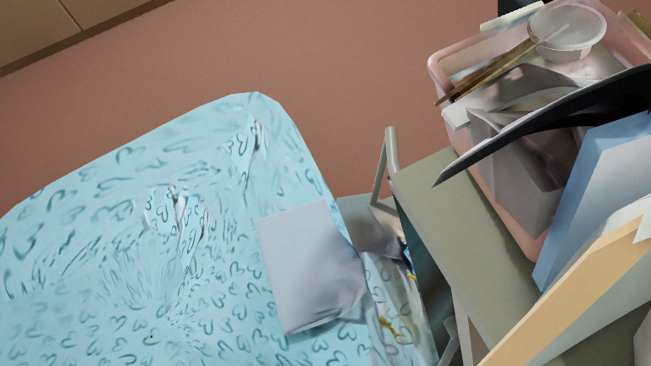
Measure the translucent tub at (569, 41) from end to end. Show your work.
Physical size ~ 8.2 cm
Edges: (532, 40), (606, 24)
Size in the image = sqrt((606 - 532)**2 + (40 - 24)**2) = 76 px
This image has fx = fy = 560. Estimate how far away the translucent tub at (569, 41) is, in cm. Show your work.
Distance = focal length * physical size / size in the image = 560 * 8.2 / 76 = 60.4 cm
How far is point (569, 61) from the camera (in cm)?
62.5
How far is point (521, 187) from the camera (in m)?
0.47
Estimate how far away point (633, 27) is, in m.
0.61
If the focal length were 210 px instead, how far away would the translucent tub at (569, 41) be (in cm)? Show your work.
Distance = focal length * physical size / size in the image = 210 * 8.2 / 76 = 22.7 cm
